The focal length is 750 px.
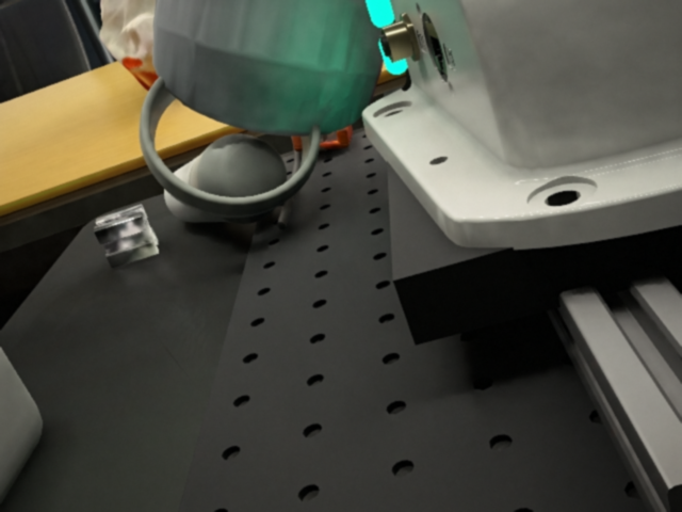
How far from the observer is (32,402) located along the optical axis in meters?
0.279

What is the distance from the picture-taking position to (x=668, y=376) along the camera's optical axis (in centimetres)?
16.1

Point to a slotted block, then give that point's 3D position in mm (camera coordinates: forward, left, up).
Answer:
(122, 235), at (419, 122, 12)

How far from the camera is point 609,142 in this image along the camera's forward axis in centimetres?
18.5

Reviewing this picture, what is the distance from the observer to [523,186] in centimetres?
19.5

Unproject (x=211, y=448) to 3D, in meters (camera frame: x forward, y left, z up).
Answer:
(0.224, 0.039, -0.058)

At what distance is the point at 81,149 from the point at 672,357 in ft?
2.011

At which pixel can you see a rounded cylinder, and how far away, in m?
[258,185], 0.363 m

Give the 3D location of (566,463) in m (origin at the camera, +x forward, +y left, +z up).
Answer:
(0.173, -0.052, -0.048)

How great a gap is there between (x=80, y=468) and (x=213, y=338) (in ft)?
0.249

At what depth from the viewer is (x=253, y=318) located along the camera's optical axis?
0.293 meters

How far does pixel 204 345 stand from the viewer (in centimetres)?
30.9

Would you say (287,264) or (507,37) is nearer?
(507,37)

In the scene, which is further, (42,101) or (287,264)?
(42,101)

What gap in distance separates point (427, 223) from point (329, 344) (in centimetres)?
6.4

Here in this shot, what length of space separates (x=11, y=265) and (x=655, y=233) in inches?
50.80

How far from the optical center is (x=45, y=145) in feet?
2.547

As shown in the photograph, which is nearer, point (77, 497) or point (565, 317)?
point (565, 317)

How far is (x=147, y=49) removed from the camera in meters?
0.718
